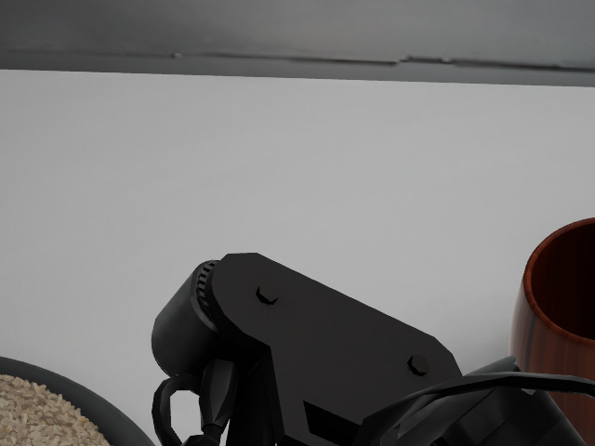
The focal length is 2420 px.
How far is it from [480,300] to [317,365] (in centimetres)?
37.7

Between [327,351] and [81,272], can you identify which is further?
[81,272]

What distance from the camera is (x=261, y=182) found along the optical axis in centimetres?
103.3

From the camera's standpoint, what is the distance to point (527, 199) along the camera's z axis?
3.329 ft

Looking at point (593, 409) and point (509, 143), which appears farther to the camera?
point (509, 143)

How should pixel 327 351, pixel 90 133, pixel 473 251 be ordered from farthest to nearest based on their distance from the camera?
1. pixel 90 133
2. pixel 473 251
3. pixel 327 351

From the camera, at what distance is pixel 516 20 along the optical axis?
1.066 m

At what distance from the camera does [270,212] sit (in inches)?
40.19

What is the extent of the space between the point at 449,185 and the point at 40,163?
0.178 meters

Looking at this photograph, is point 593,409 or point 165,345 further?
point 593,409

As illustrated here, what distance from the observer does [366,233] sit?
1.008 m

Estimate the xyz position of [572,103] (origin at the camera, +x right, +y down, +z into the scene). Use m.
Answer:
(0.119, -0.052, 1.052)

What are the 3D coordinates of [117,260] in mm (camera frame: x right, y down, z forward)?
(-75, 16, 1008)

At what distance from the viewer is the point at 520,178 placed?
40.28 inches

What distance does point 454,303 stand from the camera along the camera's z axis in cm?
97.8

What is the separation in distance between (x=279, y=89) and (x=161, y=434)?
0.488m

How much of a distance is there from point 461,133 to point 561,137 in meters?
0.043

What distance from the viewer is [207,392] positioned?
0.603 metres

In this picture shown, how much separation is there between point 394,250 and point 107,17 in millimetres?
191

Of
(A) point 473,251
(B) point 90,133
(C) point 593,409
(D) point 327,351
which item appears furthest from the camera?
(B) point 90,133

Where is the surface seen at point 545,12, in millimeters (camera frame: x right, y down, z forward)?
(109, -92, 1061)

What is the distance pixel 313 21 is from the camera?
1.083 meters

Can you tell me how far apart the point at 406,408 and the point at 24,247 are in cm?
59.8
